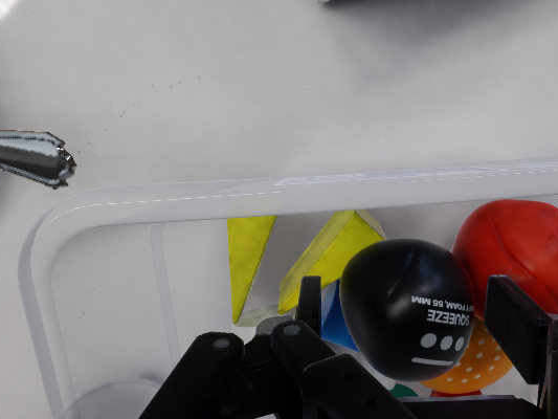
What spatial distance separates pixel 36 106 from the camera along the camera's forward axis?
8.62 inches

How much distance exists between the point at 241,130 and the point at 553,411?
17.2cm

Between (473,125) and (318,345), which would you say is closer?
(318,345)

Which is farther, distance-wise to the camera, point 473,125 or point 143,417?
point 473,125

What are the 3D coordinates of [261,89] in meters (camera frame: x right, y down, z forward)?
(-0.006, -0.057, 0.205)

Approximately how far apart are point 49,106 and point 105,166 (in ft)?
0.119

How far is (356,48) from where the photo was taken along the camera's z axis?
194 millimetres

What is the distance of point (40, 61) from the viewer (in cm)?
21.3

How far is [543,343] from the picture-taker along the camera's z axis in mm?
116

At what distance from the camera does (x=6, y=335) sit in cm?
25.6

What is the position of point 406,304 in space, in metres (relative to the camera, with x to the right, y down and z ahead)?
(0.047, 0.034, 0.145)

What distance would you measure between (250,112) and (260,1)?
0.050 meters

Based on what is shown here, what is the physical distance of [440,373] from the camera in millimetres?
155

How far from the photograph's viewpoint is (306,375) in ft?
0.312

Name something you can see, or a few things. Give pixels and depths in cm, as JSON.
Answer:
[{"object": "metal cake server", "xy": [42, 154], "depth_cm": 15.1}, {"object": "yellow toy wedge", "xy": [251, 236], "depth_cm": 19.3}]

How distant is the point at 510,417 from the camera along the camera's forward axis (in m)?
0.082

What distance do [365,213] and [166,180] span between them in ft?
0.332
